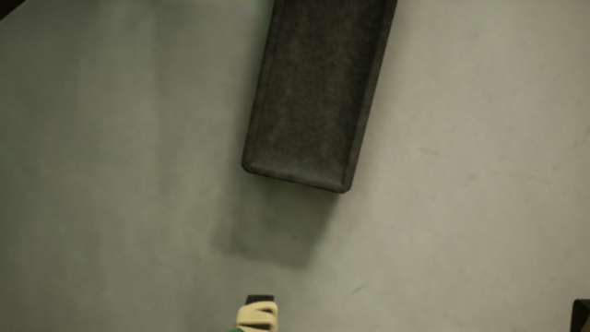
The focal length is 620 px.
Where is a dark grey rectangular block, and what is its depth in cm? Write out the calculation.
Pixel: (312, 148)
Opposite edges: (260, 72), (373, 98)
Span in the image = √((373 - 260)² + (98 - 72)²) = 116 px
Real span ≈ 4.8 cm
Depth = focal length × real span / span in the image = 620 × 4.8 / 116 = 25.7 cm
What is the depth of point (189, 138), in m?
0.296
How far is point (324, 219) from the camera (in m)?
0.301
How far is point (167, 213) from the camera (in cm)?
30.4
